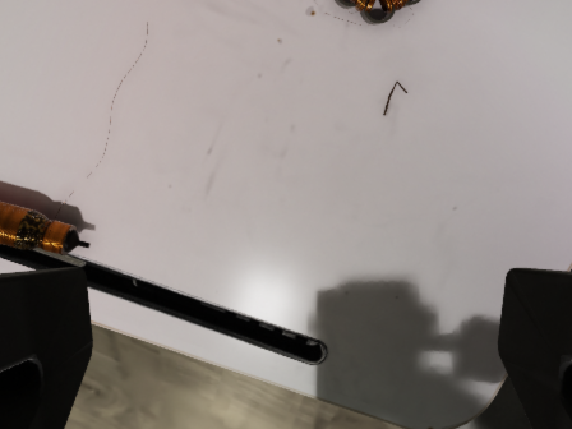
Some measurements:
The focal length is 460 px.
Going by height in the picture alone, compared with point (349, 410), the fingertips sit higher.
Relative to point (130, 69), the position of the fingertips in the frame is lower.
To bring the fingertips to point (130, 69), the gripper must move 10.4 cm left, 3.5 cm up and 26.4 cm forward.
